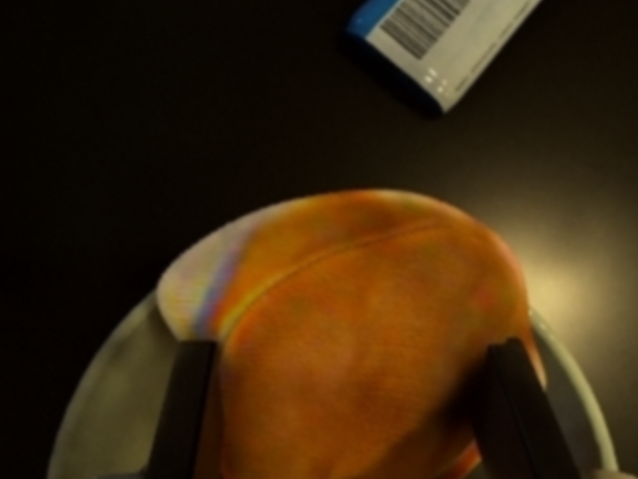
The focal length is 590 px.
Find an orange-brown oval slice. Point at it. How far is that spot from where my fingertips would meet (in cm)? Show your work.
Where the fingertips would meet: at (349, 364), depth ≈ 11.7 cm
Orange-brown oval slice: at (331, 365), depth ≈ 10.7 cm
Forward = object depth − fingertip depth = 10.7 − 11.7 = -1.0 cm
Right of the fingertips ≈ -0.4 cm
Down from the fingertips ≈ -0.2 cm
Distance = √(forward² + right² + down²) = √((-1.0)² + (-0.4)² + (-0.2)²) = 1.1 cm
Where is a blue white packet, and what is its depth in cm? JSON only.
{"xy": [454, 24], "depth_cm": 18.5}
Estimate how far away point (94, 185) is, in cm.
19.0
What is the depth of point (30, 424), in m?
0.178
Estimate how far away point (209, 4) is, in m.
0.200
